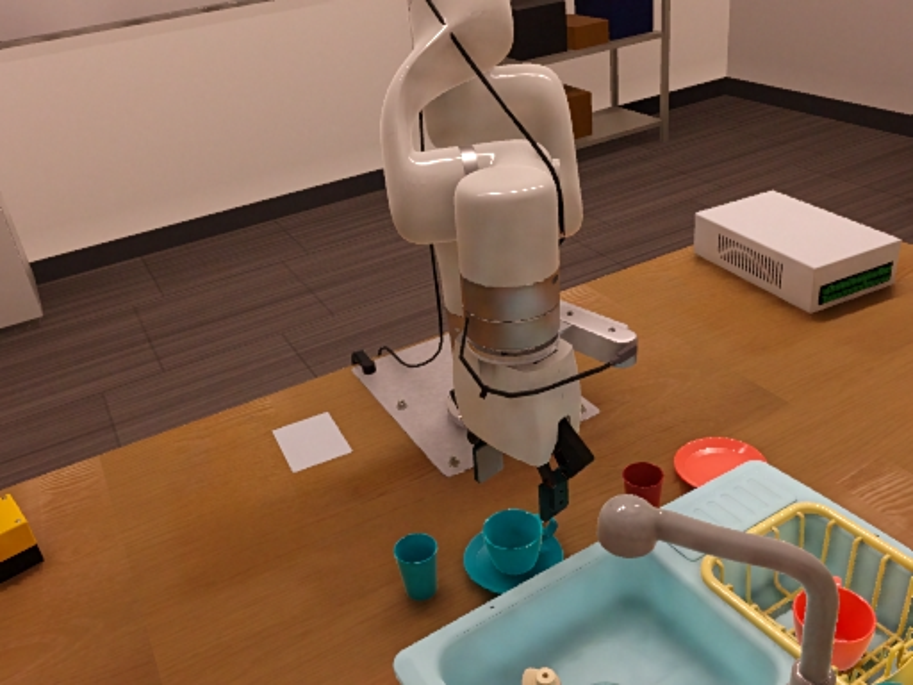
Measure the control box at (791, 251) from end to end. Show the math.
Actual size ≈ 29.8 cm
Edges: (695, 215), (884, 287)
Size in pixels = √((884 - 695)² + (287 - 215)²) = 202 px
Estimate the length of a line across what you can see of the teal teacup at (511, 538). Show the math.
Actual size ≈ 6.4 cm
Edges: (495, 565), (529, 512)
Size in pixels = √((529 - 495)² + (565 - 512)²) = 63 px
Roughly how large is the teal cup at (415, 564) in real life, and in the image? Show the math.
Actual size ≈ 6.1 cm
Edges: (415, 533), (415, 598)
Size in pixels = 598 - 533 = 65 px
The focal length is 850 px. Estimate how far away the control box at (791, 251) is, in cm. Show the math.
Distance = focal length × actual size / size in pixels = 850 × 29.8 / 202 = 125.4 cm
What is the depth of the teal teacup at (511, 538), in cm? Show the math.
Distance = focal length × actual size / size in pixels = 850 × 6.4 / 63 = 86.3 cm
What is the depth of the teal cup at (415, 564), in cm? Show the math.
Distance = focal length × actual size / size in pixels = 850 × 6.1 / 65 = 79.8 cm
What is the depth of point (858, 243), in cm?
122.5
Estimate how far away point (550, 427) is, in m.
0.685
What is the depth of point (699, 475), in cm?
93.7
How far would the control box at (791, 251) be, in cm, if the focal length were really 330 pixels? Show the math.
Distance = focal length × actual size / size in pixels = 330 × 29.8 / 202 = 48.7 cm
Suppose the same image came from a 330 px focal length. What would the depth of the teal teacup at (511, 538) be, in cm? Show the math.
Distance = focal length × actual size / size in pixels = 330 × 6.4 / 63 = 33.5 cm
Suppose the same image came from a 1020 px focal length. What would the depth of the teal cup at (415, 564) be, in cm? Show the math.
Distance = focal length × actual size / size in pixels = 1020 × 6.1 / 65 = 95.7 cm
